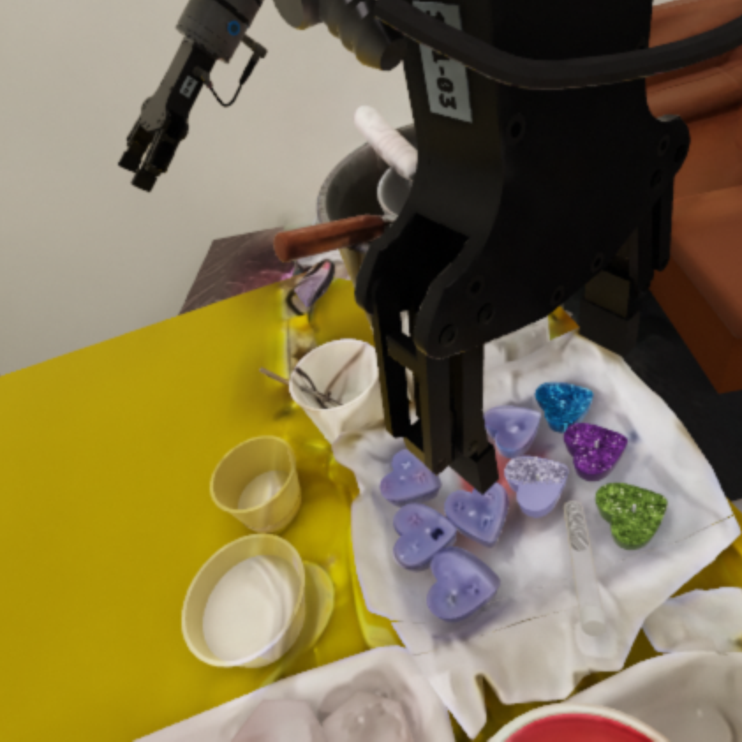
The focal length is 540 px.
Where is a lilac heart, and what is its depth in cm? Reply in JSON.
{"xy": [478, 522], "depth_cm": 31.3}
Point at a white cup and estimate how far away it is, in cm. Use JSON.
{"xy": [341, 365], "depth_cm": 40.3}
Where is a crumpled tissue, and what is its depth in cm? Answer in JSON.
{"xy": [734, 608], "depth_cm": 26.1}
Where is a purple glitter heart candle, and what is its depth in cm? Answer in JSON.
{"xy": [586, 452], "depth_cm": 33.2}
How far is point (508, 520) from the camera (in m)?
0.323
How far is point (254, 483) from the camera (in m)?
0.375
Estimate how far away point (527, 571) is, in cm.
29.9
